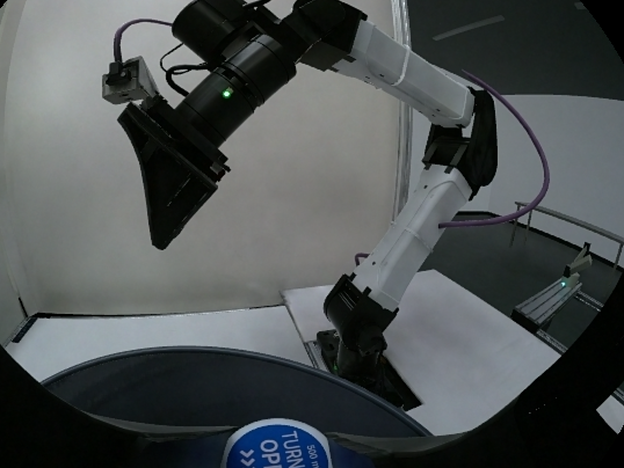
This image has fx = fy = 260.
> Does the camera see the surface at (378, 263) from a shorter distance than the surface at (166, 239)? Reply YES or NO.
NO
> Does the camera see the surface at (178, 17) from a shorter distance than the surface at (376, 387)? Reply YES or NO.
YES
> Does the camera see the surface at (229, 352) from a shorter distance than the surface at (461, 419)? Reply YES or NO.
YES
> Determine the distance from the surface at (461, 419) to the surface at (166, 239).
44.5 cm
